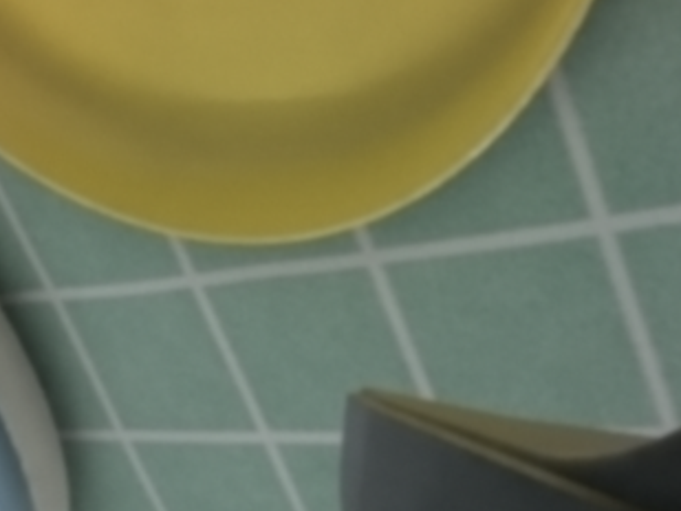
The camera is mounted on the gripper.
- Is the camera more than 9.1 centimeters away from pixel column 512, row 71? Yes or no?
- yes
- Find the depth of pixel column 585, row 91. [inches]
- 8.1 inches
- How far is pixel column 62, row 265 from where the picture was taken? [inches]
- 11.9 inches
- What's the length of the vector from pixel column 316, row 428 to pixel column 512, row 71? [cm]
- 10.5 centimeters
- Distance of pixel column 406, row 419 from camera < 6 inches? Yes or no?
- yes
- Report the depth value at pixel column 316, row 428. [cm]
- 27.9 centimeters
